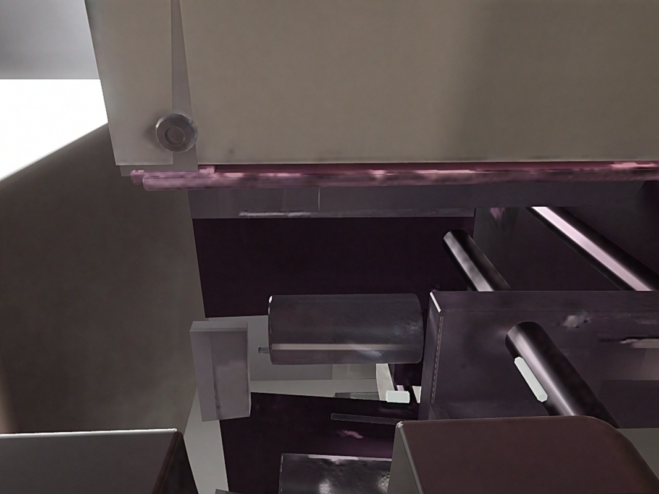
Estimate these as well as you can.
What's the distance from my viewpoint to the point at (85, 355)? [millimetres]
605 mm

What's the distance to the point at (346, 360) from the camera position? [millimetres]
615 mm

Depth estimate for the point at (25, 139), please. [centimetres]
59.4 cm

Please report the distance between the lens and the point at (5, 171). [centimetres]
47.1 cm

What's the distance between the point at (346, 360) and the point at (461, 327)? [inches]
7.1 in

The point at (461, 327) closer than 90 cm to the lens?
yes

